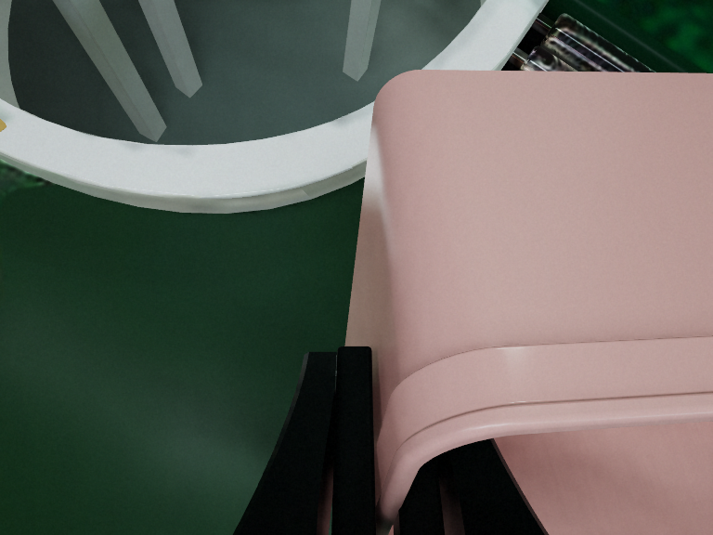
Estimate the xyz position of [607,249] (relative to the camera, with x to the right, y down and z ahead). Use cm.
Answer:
(4.4, -0.3, 9.9)

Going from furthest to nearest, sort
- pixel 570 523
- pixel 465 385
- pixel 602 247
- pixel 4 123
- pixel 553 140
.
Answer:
pixel 4 123
pixel 570 523
pixel 553 140
pixel 602 247
pixel 465 385

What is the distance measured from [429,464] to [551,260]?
0.042 m

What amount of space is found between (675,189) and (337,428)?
8.2 centimetres

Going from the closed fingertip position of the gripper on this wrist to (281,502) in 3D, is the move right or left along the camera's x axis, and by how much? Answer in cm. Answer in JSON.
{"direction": "left", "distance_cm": 1.7}

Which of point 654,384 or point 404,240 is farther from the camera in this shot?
point 404,240

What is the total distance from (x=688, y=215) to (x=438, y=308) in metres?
0.056

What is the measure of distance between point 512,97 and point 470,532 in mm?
96

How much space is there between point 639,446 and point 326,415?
0.271 m

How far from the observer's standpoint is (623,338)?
86 mm

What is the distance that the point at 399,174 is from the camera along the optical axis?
117 mm

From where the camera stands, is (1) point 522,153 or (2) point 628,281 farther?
(1) point 522,153

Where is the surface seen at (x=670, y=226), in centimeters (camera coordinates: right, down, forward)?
(5.9, -0.8, 10.5)

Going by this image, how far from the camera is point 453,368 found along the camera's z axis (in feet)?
0.262

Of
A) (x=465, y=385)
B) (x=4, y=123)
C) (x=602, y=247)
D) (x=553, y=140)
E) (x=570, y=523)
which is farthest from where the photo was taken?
(x=4, y=123)

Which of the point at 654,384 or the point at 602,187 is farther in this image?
the point at 602,187

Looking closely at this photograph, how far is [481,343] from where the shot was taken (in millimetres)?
83

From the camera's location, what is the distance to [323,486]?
9.9cm

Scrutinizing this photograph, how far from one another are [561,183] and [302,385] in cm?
6.5

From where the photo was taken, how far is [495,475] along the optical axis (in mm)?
95

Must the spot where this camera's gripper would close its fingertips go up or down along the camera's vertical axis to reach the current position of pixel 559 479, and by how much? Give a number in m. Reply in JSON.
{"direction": "down", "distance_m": 0.094}

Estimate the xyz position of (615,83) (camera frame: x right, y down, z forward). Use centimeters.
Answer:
(6.6, -4.7, 14.2)

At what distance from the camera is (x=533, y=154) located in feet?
0.386

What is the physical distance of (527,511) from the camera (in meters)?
0.090

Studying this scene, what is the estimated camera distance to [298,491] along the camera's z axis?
9.2 centimetres

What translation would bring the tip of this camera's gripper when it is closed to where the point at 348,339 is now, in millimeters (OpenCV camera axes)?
(-8, 10, 84)

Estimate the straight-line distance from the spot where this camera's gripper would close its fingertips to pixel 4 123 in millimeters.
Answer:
322
